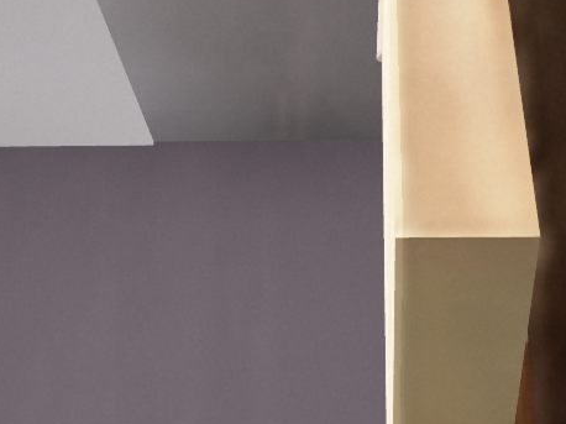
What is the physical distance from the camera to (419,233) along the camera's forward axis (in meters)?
0.15

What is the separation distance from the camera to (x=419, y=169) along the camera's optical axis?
156 millimetres

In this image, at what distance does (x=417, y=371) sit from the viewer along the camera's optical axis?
16.6cm

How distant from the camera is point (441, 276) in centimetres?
15.2

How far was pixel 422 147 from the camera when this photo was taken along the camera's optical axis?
159 millimetres

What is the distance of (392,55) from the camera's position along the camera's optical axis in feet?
0.57

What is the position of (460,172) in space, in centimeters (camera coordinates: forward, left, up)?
(15.5, -2.3, 0.5)

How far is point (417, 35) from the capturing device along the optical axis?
6.98 inches

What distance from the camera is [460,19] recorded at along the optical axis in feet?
0.59

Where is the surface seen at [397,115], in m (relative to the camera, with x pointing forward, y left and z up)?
(0.165, -0.015, 0.013)

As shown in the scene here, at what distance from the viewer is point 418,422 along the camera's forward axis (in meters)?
0.17
